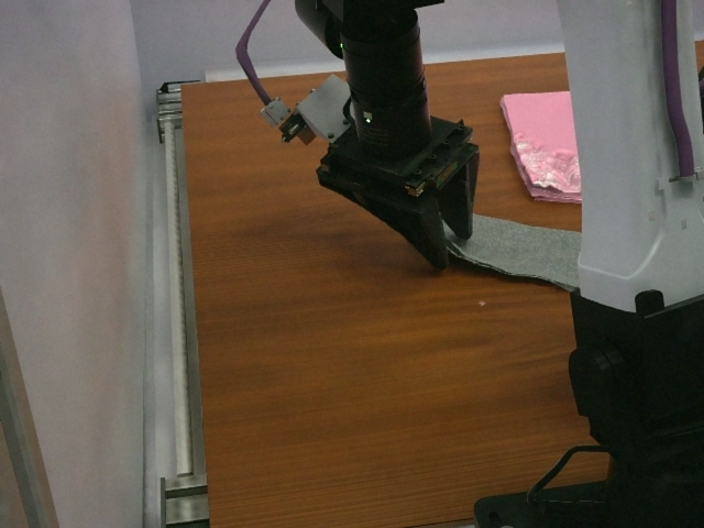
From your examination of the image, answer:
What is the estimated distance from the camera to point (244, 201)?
0.977 meters

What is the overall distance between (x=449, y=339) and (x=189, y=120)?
46.1cm

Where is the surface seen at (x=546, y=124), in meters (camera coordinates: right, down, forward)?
(0.195, -0.140, 1.074)

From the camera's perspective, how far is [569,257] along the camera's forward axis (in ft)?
2.862

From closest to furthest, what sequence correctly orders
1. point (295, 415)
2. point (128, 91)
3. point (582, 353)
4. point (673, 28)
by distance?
point (673, 28) < point (582, 353) < point (295, 415) < point (128, 91)

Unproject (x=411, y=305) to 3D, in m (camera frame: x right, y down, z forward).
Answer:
(0.047, 0.032, 0.833)

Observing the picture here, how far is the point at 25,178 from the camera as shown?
41.3 cm

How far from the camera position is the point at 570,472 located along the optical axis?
67.4 centimetres

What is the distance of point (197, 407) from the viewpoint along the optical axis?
0.778 m

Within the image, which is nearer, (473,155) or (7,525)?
(7,525)

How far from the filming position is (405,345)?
2.588ft

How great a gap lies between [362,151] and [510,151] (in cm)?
26.2

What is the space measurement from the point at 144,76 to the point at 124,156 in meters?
0.378

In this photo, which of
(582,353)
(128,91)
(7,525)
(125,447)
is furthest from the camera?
(128,91)

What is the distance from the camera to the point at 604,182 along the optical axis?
52.5 cm

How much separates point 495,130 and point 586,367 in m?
0.583

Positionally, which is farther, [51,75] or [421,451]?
[421,451]

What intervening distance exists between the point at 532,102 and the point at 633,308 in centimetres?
62.8

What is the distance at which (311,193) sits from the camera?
0.988 metres

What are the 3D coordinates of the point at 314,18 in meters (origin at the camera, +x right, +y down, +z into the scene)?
(-0.029, -0.185, 0.803)

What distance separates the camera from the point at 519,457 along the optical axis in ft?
2.255

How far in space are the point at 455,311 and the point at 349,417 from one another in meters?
0.146

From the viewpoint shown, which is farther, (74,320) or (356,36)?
(356,36)
